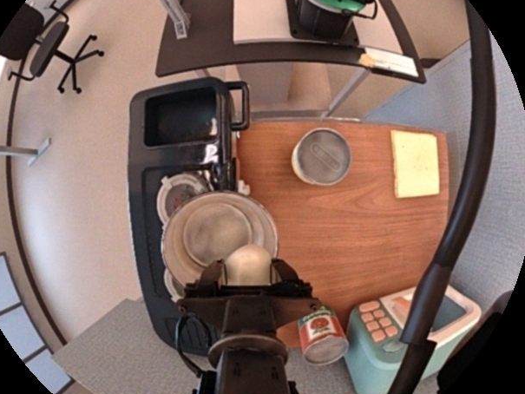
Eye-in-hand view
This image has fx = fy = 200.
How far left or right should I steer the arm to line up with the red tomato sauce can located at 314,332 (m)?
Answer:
right by 0.092 meters
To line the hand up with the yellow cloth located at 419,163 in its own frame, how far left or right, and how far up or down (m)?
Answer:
right by 0.281 meters and up by 0.116 meters
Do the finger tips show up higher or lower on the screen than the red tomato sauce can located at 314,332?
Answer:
higher
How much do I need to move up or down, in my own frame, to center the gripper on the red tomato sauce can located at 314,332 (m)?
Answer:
down by 0.122 meters
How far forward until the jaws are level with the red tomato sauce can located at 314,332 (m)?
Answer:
0.024 meters
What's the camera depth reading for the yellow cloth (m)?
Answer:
0.236 meters
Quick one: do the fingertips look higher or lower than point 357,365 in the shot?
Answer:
higher
